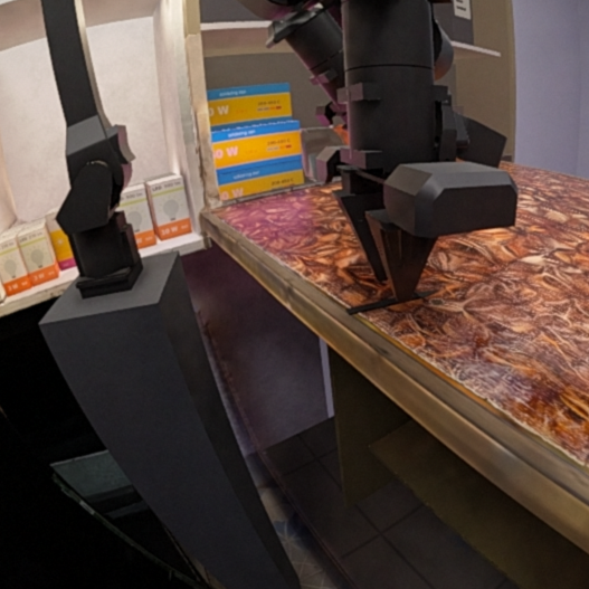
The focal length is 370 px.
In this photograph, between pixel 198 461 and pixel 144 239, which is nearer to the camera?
pixel 198 461

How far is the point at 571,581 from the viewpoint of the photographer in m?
0.520

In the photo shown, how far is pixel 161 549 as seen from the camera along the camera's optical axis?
750mm

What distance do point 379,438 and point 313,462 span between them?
437 millimetres

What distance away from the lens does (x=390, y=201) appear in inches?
6.82

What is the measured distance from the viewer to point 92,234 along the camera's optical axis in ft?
1.089

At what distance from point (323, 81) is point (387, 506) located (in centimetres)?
132.9

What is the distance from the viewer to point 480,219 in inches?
6.00

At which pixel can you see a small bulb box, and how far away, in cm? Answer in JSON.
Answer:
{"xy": [13, 266], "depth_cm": 51.9}

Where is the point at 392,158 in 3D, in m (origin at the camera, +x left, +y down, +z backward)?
(-0.056, -0.080, -0.201)

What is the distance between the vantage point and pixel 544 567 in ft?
1.922

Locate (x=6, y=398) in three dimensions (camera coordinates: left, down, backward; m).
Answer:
(0.725, 0.258, -0.710)

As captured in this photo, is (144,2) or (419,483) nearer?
(144,2)

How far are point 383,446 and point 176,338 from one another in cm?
90.3

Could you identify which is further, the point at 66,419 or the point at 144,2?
the point at 66,419

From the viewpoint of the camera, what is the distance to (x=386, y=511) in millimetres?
1154

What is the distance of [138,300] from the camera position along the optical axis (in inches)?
13.42

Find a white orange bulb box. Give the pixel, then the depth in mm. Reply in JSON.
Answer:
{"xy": [171, 206], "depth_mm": 648}

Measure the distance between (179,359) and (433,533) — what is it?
3.811ft
